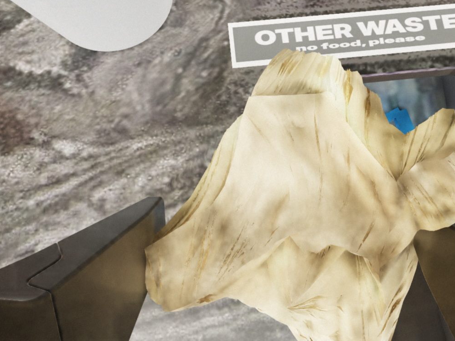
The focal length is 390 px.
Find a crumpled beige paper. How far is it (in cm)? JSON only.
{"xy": [318, 222], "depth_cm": 8.8}
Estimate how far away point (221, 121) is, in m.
0.254
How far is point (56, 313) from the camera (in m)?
0.060
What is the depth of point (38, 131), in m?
0.250
